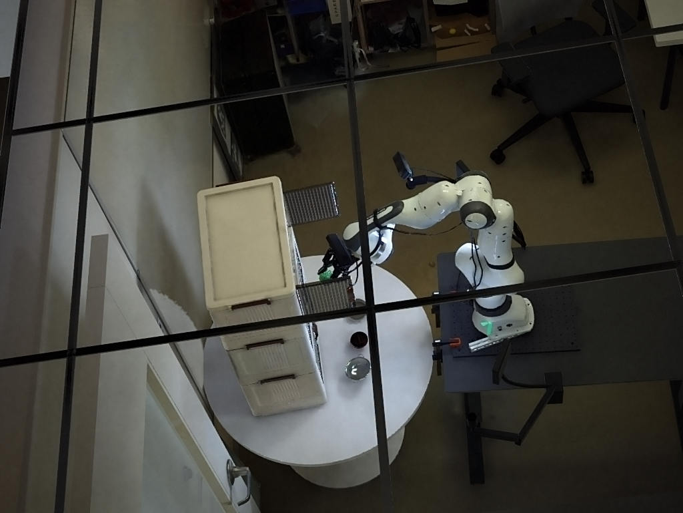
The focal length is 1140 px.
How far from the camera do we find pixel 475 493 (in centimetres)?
481.0

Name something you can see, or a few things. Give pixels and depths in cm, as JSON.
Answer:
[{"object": "small colander", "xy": [354, 372], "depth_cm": 435.4}, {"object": "white storage cabinet", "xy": [285, 388], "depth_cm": 417.2}, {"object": "office chair", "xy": [544, 76], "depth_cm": 527.3}]

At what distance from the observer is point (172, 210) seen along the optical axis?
4.273 meters

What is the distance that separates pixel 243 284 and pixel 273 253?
14.7 centimetres

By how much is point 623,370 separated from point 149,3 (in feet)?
7.300

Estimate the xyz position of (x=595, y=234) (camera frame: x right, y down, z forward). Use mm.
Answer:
(1214, -107, 5429)

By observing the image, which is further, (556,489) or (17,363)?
(556,489)

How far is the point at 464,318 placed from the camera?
4.222m

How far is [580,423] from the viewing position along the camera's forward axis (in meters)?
4.921

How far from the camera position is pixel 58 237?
2904 mm

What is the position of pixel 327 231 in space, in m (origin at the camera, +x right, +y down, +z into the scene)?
(-0.071, -0.124, 5.640)

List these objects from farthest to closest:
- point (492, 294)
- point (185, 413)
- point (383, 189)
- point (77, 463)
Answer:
point (383, 189)
point (185, 413)
point (77, 463)
point (492, 294)

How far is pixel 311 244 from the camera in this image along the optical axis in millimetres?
5611

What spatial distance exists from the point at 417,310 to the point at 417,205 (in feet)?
2.960

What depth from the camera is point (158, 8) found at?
14.687 ft

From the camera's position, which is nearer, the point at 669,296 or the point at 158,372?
the point at 158,372

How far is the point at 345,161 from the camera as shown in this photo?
586.3 cm

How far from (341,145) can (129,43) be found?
212.8 centimetres
